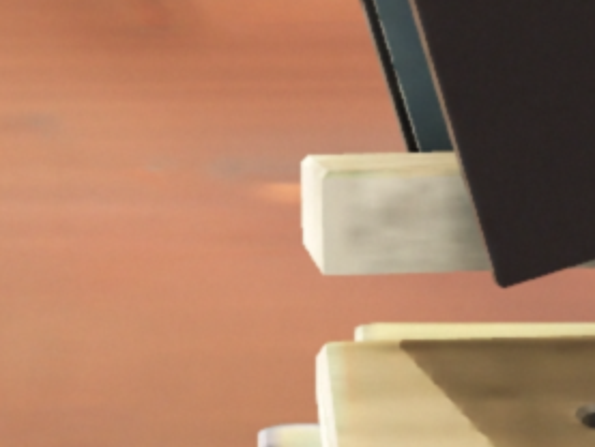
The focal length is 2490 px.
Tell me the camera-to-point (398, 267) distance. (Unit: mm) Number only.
265
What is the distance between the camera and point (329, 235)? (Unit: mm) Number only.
265
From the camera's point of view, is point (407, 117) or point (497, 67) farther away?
point (407, 117)
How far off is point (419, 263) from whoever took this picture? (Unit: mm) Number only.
265
